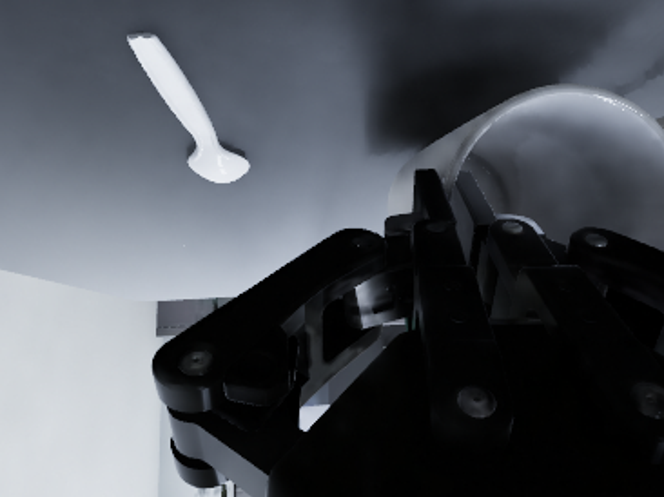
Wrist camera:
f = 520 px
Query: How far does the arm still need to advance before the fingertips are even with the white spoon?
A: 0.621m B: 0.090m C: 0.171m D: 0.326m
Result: B: 0.090m
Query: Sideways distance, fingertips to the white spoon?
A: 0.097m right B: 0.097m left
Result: B: 0.097m left
